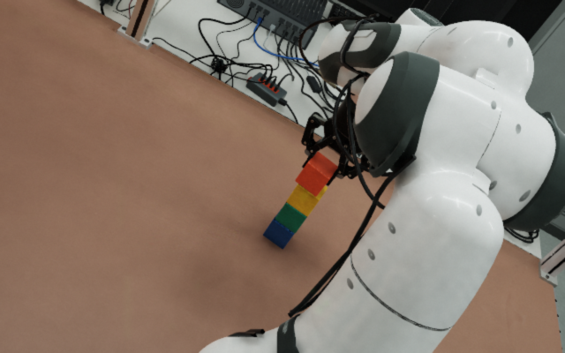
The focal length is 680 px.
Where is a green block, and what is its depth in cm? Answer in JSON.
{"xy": [290, 213], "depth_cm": 129.8}
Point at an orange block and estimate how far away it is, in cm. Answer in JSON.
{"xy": [316, 181], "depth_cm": 122.8}
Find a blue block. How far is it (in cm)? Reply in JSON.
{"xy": [283, 233], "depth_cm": 132.6}
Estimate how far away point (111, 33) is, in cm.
159.6
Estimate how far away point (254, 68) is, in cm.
170.1
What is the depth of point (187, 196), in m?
1.335
